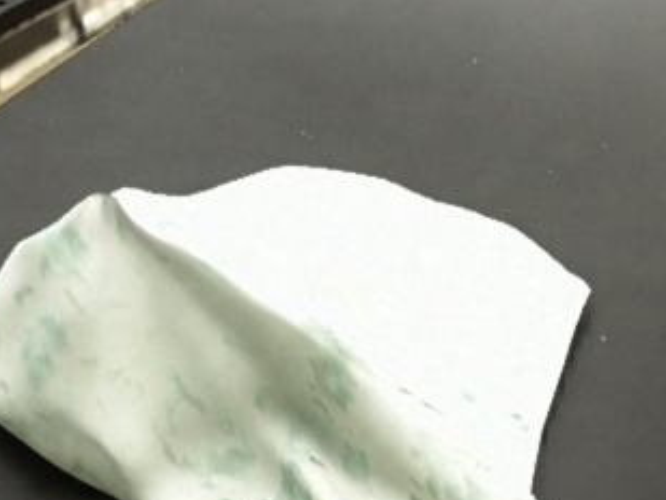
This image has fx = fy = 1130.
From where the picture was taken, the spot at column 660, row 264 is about 19.5 inches away.
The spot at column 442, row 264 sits 17.0 inches from the camera.
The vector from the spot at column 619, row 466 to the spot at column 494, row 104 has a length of 8.8 inches.
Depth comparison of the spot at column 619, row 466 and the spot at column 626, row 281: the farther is the spot at column 626, row 281.
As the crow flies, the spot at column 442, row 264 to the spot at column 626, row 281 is 3.8 inches.
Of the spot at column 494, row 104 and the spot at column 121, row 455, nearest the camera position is the spot at column 121, row 455.
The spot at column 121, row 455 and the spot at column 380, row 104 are 10.4 inches apart.
